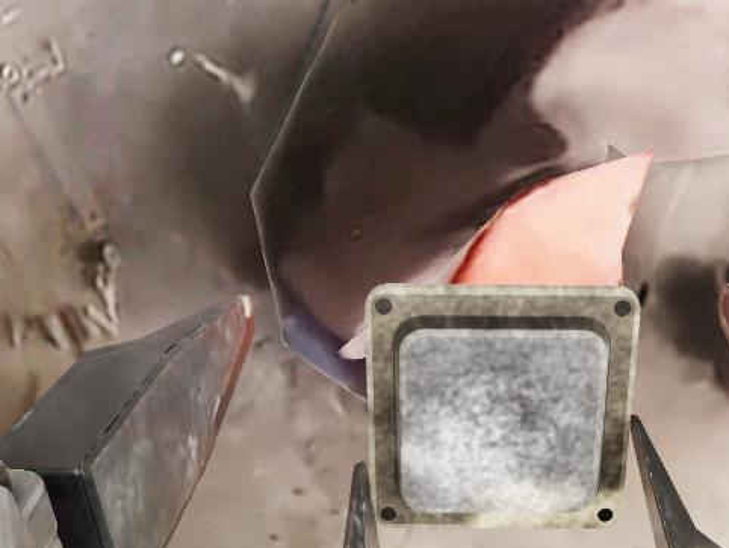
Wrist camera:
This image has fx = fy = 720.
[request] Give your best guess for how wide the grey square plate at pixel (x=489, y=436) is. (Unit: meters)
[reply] 0.065 metres
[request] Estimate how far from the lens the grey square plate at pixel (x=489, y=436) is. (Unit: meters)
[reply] 0.172 metres
